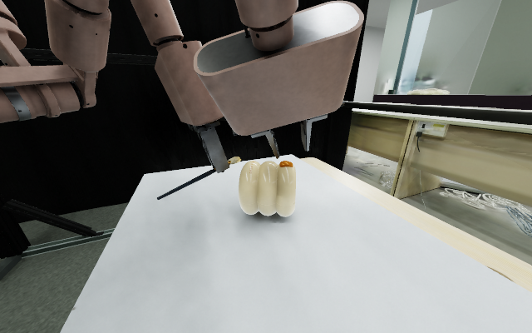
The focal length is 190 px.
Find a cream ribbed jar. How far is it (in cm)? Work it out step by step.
Location: (272, 190)
Endpoints: (238, 188), (295, 188)
Apparent size = 295 - 238 = 57 px
Actual size ~ 9.7 cm
Depth = focal length * actual size / apparent size = 190 * 9.7 / 57 = 32.3 cm
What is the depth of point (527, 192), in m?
0.996
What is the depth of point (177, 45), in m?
0.216
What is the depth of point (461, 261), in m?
0.265
